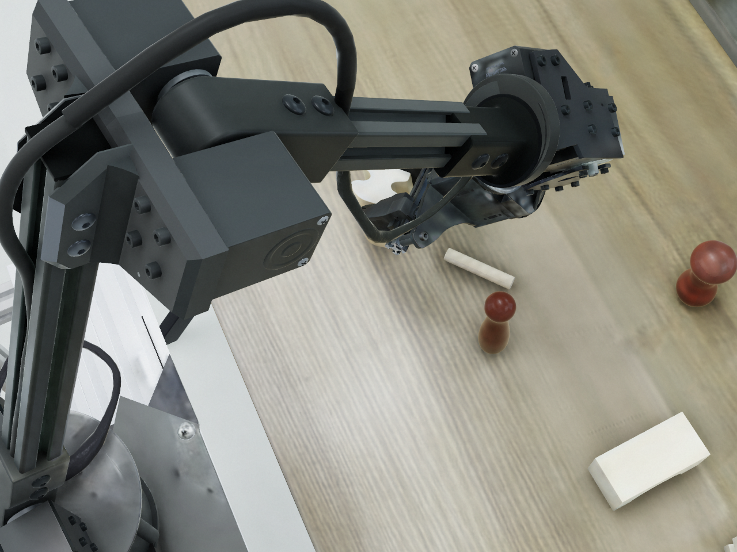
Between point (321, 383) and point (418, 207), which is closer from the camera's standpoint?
point (418, 207)

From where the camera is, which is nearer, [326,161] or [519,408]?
[326,161]

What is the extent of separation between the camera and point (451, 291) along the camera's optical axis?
66.3 centimetres

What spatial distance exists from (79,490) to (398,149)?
0.261 meters

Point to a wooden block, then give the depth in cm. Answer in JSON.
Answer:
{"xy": [635, 467], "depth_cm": 58.5}

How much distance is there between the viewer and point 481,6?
749mm

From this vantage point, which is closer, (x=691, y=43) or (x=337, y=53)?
(x=337, y=53)

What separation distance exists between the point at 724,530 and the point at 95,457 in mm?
363

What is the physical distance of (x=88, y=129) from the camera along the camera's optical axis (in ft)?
0.970

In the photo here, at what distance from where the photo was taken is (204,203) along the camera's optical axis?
0.947ft

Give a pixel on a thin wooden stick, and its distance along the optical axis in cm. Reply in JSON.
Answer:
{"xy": [477, 265], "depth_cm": 65.9}

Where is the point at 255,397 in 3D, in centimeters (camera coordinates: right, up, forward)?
(-7.1, -7.7, 64.0)

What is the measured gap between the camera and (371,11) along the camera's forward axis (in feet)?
2.465

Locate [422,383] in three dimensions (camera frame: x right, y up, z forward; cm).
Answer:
(3.4, -6.8, 63.9)

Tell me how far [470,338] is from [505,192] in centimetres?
12.5

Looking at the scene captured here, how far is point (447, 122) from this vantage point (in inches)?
16.45

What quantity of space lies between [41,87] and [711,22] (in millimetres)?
571

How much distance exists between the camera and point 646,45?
0.730 meters

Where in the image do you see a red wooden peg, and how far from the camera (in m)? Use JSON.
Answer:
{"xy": [708, 269], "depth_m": 0.602}

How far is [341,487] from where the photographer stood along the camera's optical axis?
0.616m
